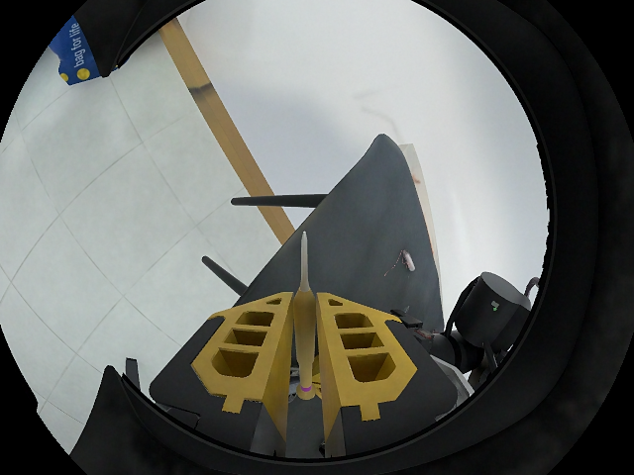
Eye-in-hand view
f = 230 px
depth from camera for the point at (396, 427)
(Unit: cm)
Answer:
3.0 centimeters
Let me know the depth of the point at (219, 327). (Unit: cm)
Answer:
6.1 centimeters
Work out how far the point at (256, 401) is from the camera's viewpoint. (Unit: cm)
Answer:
3.5 centimeters
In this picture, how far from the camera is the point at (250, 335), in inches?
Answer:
2.5 inches
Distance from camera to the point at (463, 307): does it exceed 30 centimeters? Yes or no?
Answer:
No
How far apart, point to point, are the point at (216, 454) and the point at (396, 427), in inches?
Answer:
1.4 inches
